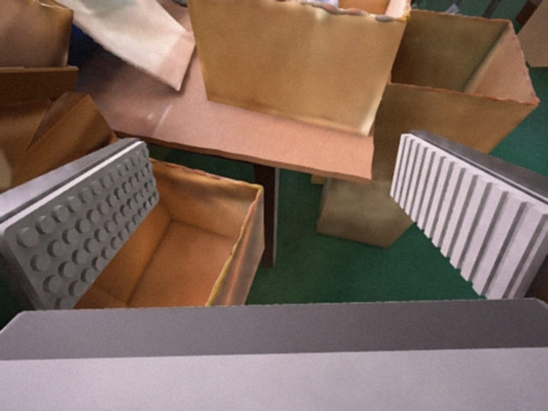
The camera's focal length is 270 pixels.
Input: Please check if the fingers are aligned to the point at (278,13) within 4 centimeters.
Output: No
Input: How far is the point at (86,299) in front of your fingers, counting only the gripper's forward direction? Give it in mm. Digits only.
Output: 199
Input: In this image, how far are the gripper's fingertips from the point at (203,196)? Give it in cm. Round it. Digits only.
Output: 41
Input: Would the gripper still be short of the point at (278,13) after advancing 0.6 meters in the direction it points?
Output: No
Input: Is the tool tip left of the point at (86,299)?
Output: No
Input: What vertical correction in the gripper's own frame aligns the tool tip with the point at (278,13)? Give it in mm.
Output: 89 up
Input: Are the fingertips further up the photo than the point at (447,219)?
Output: Yes
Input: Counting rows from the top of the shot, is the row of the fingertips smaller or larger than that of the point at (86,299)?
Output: Smaller
